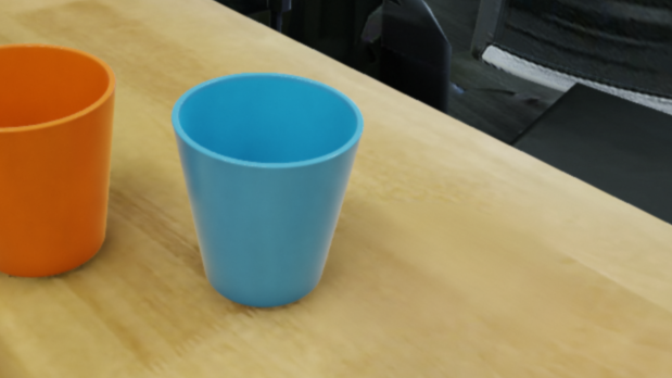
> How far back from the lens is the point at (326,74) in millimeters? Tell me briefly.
534mm or so.
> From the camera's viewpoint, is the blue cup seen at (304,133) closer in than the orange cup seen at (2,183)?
no
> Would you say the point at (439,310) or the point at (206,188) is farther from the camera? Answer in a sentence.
The farther one is the point at (439,310).
